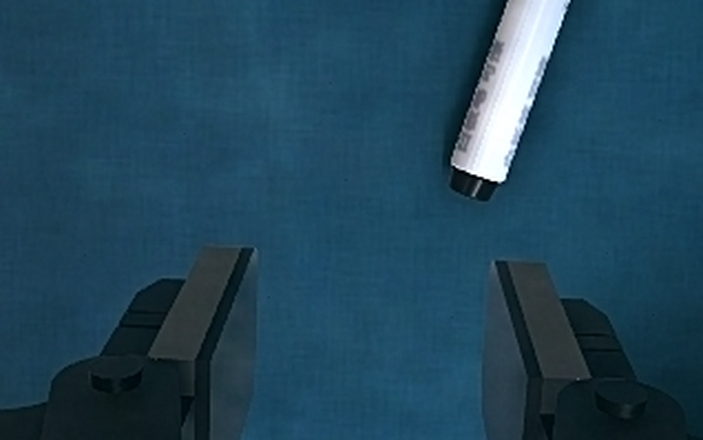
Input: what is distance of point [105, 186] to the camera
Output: 36.0 centimetres
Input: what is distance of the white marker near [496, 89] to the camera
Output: 33.5 centimetres
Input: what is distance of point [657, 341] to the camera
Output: 36.4 centimetres
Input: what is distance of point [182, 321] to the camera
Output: 13.0 centimetres
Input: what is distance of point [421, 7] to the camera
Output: 34.8 centimetres
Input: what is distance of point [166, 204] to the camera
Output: 36.1 centimetres
